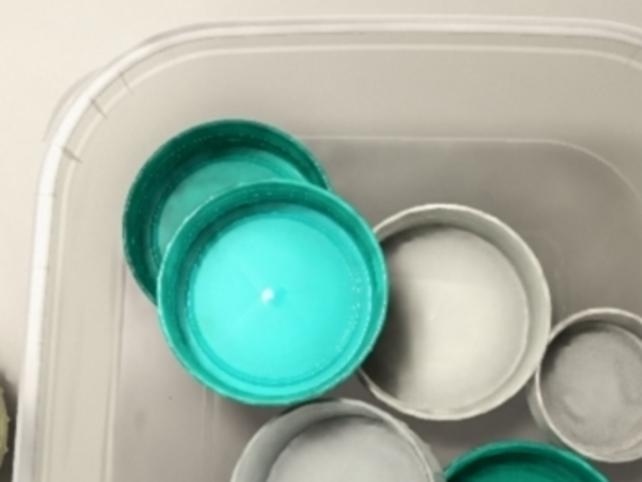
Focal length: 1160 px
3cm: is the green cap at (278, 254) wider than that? yep
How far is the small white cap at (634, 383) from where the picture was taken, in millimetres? about 222mm
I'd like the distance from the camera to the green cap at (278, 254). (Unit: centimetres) about 21.8cm
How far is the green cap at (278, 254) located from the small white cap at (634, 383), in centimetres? about 7.3cm
